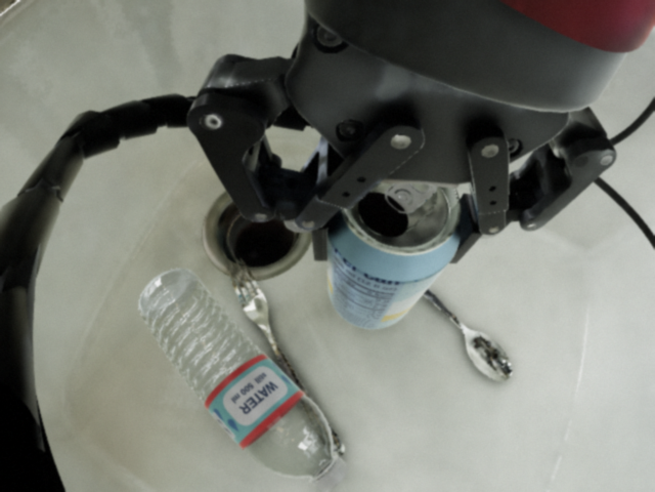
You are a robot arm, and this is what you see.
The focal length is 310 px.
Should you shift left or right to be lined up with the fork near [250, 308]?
Left.
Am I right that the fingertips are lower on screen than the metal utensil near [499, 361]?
No.
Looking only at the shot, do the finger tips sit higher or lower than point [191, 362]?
Higher.
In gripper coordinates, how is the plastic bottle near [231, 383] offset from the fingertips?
Left 9.1cm, down 7.5cm, forward 3.8cm.
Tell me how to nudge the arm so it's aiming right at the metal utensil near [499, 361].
Right 11.9cm, down 6.5cm.
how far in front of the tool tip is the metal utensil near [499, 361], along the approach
9.0cm.
